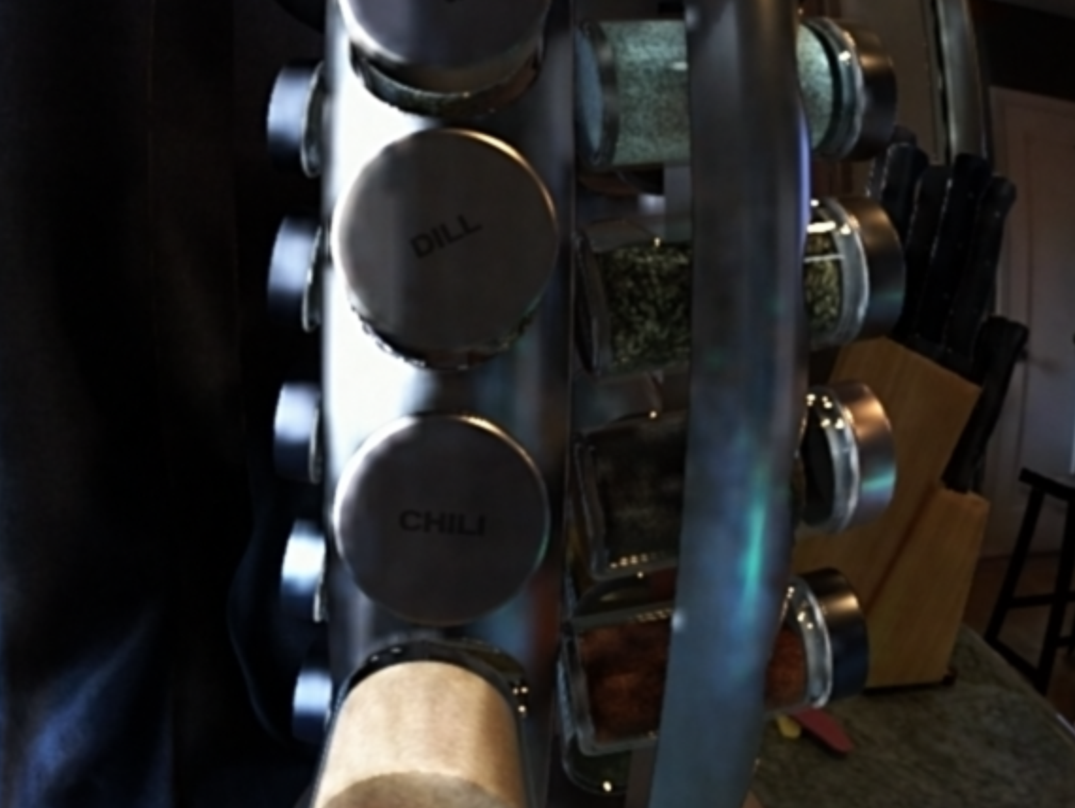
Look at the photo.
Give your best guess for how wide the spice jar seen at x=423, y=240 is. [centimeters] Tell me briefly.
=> Around 4.4cm, I'd say.
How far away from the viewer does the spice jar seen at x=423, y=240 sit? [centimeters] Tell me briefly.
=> Somewhere near 14.0cm.
